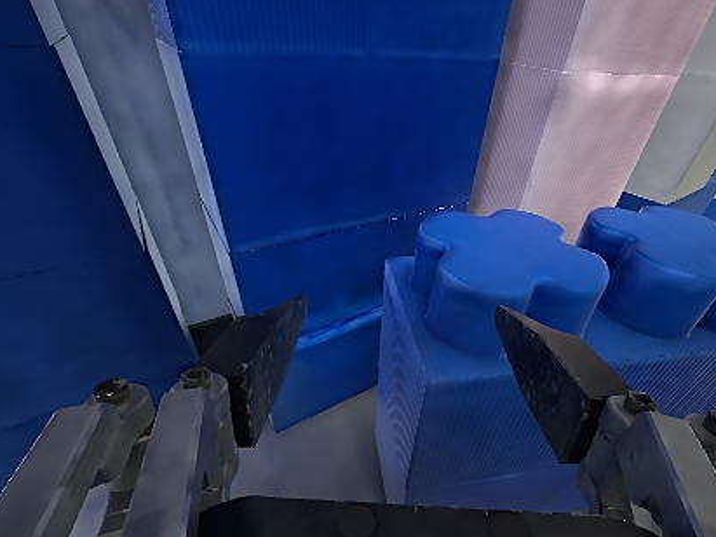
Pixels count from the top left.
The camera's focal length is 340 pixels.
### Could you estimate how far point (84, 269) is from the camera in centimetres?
32.1 cm.

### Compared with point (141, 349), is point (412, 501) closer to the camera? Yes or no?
Yes.

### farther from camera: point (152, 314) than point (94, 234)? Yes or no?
Yes.

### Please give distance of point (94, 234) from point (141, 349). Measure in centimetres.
13.3 cm.

